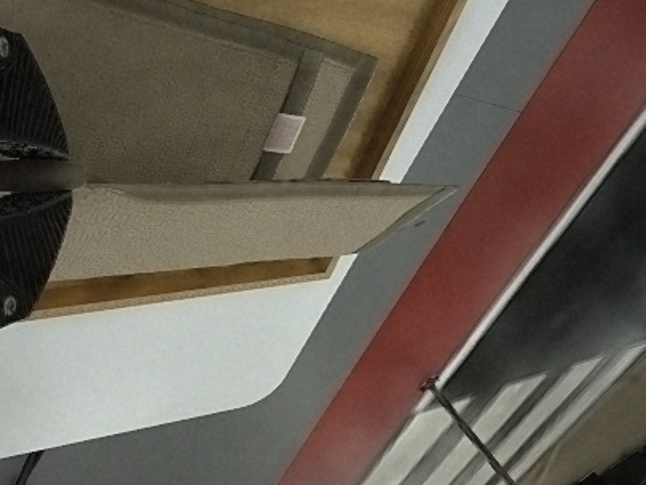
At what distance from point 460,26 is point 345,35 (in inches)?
4.13

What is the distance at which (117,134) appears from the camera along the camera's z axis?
0.32 m

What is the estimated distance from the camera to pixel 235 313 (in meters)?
0.50

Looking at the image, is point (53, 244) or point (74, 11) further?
point (74, 11)

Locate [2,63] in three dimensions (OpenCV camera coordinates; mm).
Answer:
(-75, -42, 136)

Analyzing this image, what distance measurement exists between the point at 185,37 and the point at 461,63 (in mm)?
229

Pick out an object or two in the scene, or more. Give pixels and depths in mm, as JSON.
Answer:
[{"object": "wooden tray", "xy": [441, 8], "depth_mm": 381}]

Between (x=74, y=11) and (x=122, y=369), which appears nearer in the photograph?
(x=74, y=11)

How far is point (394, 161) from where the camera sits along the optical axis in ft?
1.59

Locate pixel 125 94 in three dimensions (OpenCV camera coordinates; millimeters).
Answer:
(-102, -76, 304)

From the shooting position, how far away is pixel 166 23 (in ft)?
0.95

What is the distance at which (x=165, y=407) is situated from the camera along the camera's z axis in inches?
21.30

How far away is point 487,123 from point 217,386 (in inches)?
64.83

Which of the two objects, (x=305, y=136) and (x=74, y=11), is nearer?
(x=74, y=11)

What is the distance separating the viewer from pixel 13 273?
0.481ft

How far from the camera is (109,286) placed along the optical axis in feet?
1.27

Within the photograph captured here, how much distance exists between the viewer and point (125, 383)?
1.596 ft

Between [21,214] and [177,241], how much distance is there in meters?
0.12
